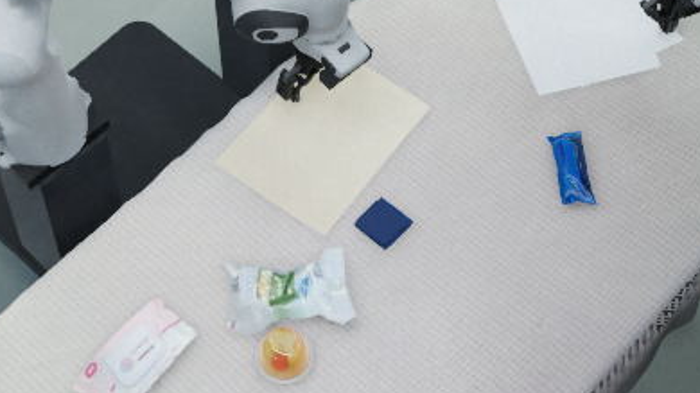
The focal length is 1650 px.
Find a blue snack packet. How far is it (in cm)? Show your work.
Position in the image: (575, 165)
Edge pixels: (563, 134), (578, 200)
Apparent span = √((578 - 563)² + (200 - 134)²) = 68 px
Actual span ≈ 11.2 cm
Distance = focal length × actual span / apparent span = 1650 × 11.2 / 68 = 271.8 cm
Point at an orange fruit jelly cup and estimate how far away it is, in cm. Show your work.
Position in the image: (295, 352)
Edge pixels: (264, 335), (305, 376)
Apparent span = √((305 - 264)² + (376 - 335)²) = 58 px
Actual span ≈ 8.7 cm
Distance = focal length × actual span / apparent span = 1650 × 8.7 / 58 = 247.5 cm
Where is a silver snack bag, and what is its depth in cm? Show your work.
Position in the image: (300, 286)
Edge pixels: (231, 298), (346, 285)
Apparent span = √((346 - 231)² + (298 - 285)²) = 116 px
Actual span ≈ 17.4 cm
Distance = focal length × actual span / apparent span = 1650 × 17.4 / 116 = 247.5 cm
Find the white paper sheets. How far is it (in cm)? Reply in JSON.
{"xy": [577, 8], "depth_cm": 280.5}
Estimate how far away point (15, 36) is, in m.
2.341
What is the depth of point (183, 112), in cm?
340.9
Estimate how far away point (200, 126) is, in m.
3.386
